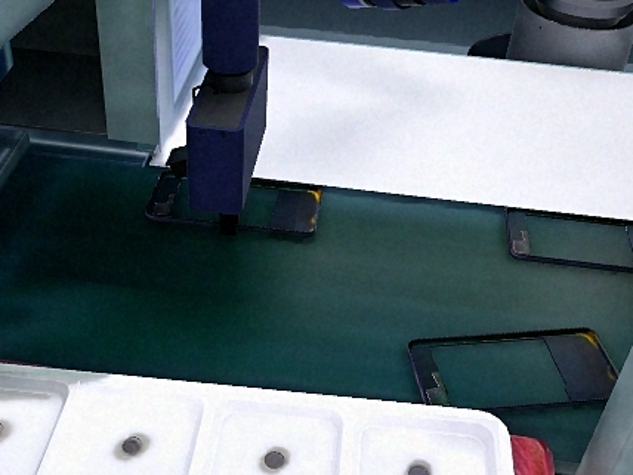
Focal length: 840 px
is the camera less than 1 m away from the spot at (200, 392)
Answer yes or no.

Yes

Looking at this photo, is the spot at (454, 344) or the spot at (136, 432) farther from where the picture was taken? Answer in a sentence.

The spot at (454, 344) is further away.

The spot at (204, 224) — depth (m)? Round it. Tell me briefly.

Around 0.80 m.

